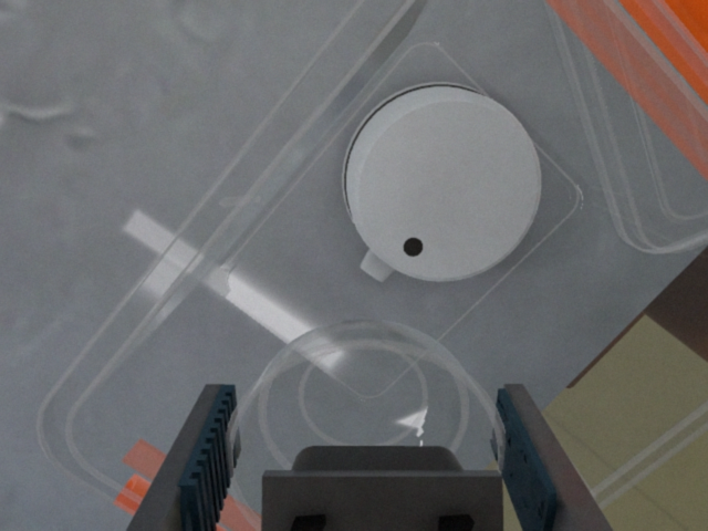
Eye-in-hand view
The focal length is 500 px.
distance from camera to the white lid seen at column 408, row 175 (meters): 0.216
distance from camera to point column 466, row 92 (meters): 0.212
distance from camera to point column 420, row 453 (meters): 0.070
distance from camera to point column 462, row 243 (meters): 0.226
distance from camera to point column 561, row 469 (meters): 0.117
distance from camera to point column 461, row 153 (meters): 0.213
